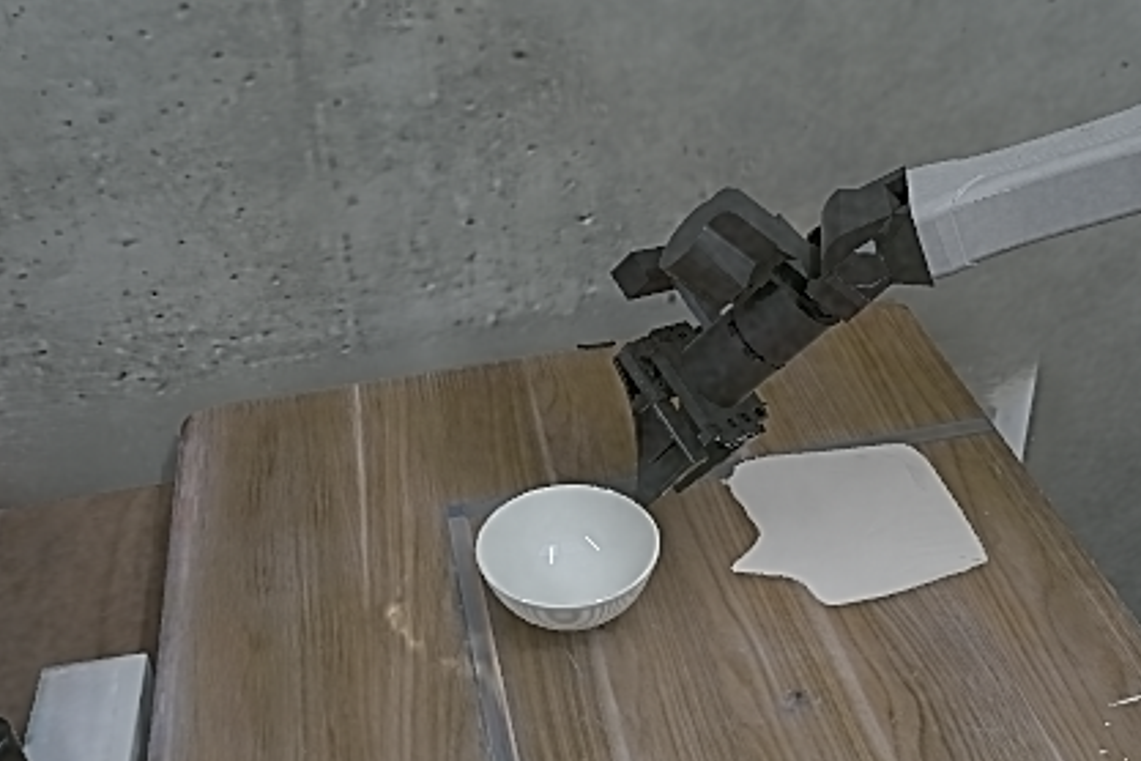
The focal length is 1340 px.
- Edge to edge, how wide is the white bowl? Reply in plain English.
- The real width of the white bowl is roughly 138 millimeters.
